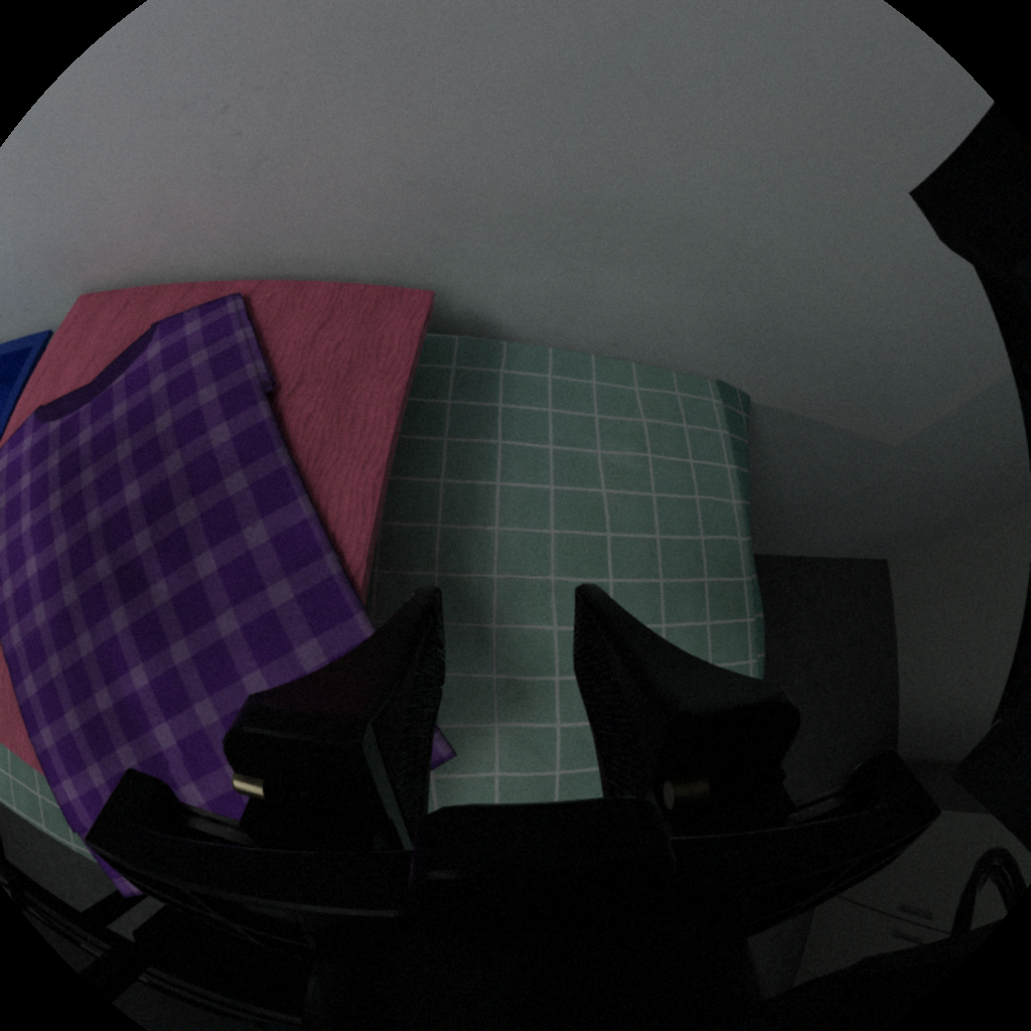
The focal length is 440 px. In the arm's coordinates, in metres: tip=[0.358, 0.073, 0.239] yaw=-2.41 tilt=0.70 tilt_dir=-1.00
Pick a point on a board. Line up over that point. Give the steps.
Board: at (359, 401)
Where the gripper would land: (464, 641)
Error right in the picture ≈ -0.080 m
Error up in the picture ≈ 0.149 m
Picture right, in the arm's axes = (cos(yaw), sin(yaw)) = (cos(-2.41), sin(-2.41)) = (-0.744, -0.668)
Picture up, in the arm's axes = (-sin(yaw), cos(yaw)) = (0.668, -0.744)
Move = error right × picture right + error up × picture up = -0.080 × (-0.744, -0.668) + 0.149 × (0.668, -0.744) = (0.159, -0.057) m
Target = tip + move = (0.358, 0.073) + (0.159, -0.057) = (0.517, 0.016) m
Length of the move = √(0.159² + (-0.057)²) = 0.169 m
Lined up before moving (within 0.02 m)? 0.169 ≥ 0.02, so no
